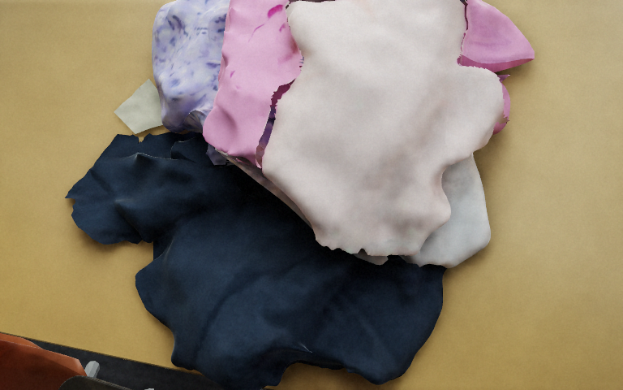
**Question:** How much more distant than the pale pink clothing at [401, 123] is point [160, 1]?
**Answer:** ~9.1 inches

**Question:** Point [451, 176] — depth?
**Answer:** ~21.7 inches

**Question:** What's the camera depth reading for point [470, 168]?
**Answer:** ~22.0 inches

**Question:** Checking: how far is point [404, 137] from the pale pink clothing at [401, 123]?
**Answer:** ~0.5 inches

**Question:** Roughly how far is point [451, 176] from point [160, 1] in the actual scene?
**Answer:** ~15.5 inches

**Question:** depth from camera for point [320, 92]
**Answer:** ~19.2 inches

